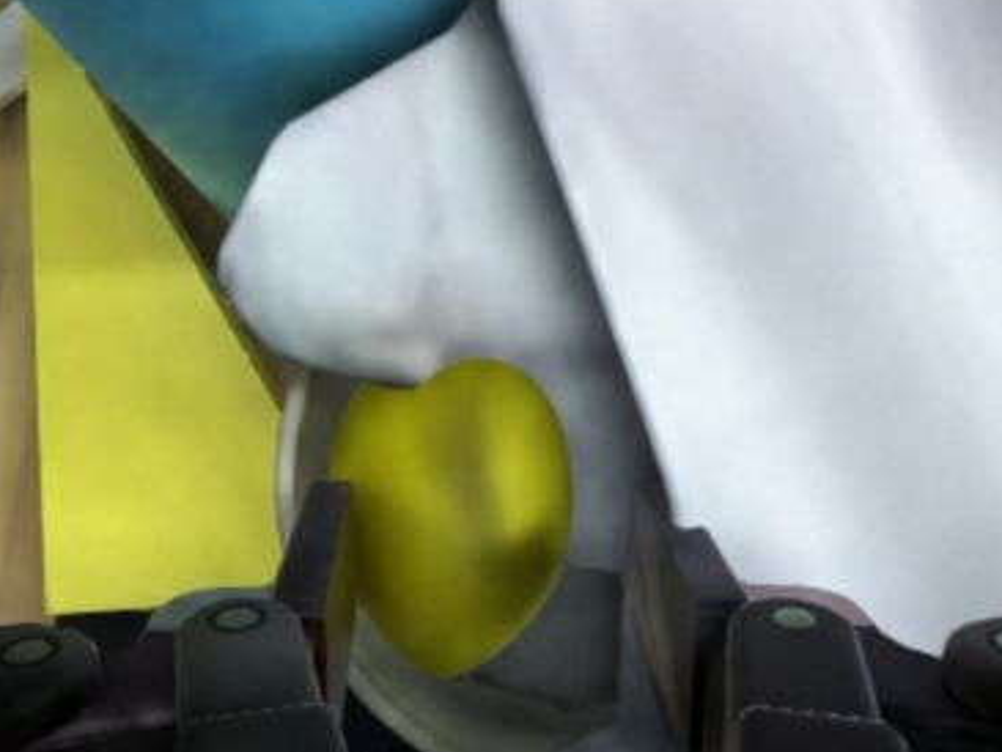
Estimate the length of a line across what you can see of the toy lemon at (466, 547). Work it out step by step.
True size ≈ 4.1 cm
Edges: (430, 379), (491, 657)
Size in the image = √((491 - 430)² + (657 - 379)²) = 285 px
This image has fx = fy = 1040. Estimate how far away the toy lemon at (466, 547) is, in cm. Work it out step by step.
Depth = focal length · true size / size in the image = 1040 · 4.1 / 285 = 15.0 cm
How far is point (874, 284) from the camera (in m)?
0.15
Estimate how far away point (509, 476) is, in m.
0.14
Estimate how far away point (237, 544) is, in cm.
23.2
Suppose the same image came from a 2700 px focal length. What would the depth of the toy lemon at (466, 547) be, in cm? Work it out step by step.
Depth = focal length · true size / size in the image = 2700 · 4.1 / 285 = 38.8 cm
